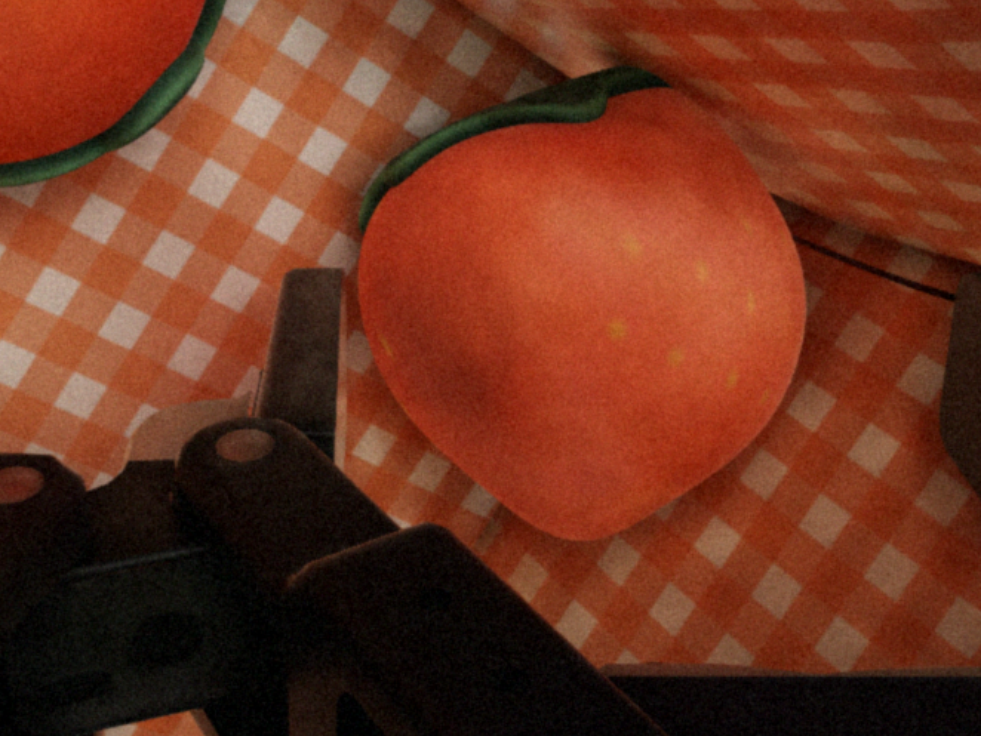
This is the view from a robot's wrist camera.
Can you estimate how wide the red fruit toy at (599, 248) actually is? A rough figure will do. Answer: 5 cm
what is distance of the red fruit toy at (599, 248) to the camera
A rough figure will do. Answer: 15 cm
